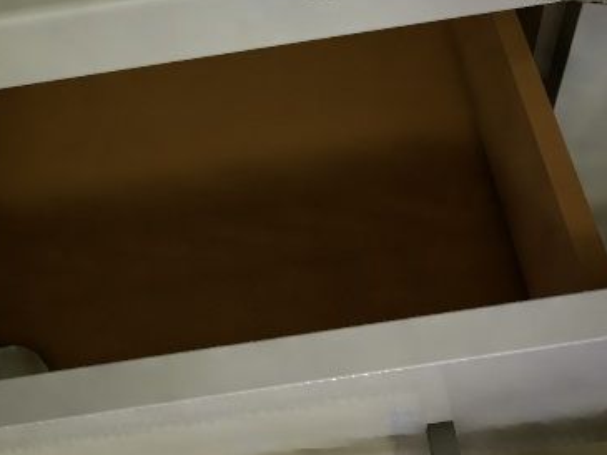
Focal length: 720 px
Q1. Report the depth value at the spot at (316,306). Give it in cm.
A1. 39.0 cm

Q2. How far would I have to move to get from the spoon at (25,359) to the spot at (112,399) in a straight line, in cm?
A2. 15.8 cm

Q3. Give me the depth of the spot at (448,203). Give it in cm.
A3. 41.4 cm

